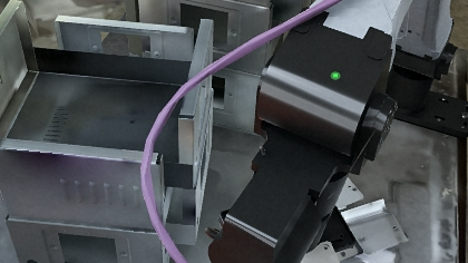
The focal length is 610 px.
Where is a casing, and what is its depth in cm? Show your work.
Location: (70, 249)
Edges: (12, 243), (169, 258)
Apparent size = sqrt((169 - 12)**2 + (258 - 243)**2) = 158 px
Real size ~ 15.8 cm
Distance = focal length * real size / apparent size = 610 * 15.8 / 158 = 61.0 cm
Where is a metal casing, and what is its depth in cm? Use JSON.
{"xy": [78, 177], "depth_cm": 54.3}
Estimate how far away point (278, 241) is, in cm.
36.3
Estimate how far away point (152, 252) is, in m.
0.607
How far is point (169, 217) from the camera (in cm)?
67.2
